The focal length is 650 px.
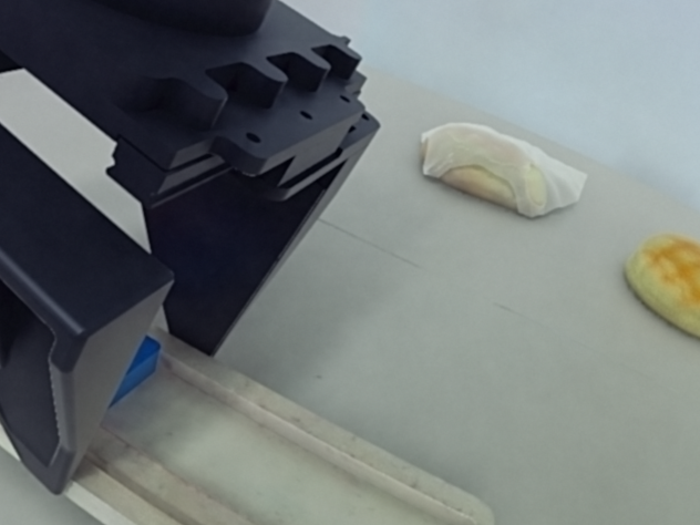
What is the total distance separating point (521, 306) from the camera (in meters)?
0.350

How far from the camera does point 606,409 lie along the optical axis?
29.3cm

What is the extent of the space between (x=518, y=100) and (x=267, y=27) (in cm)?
61.1

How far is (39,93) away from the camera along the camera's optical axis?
1.335ft

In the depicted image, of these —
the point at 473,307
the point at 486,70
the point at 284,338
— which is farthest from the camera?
the point at 486,70

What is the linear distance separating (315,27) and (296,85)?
27 mm

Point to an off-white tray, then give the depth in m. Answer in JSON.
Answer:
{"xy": [278, 493], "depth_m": 0.155}

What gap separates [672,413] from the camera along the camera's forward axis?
306 mm

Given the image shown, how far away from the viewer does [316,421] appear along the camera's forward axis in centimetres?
17.5

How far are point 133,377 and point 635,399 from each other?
0.251 metres

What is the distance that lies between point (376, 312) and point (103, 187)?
0.514 ft

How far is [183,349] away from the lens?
182 mm

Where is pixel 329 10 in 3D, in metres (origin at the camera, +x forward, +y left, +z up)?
(0.718, 0.016, 0.290)

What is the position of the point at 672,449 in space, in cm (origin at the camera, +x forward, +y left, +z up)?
(28.1, -15.8, -8.8)

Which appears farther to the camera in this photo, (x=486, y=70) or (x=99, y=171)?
(x=486, y=70)

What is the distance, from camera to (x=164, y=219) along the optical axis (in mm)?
172

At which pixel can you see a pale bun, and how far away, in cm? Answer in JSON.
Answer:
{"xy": [472, 165], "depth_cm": 45.2}

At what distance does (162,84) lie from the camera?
0.082 m
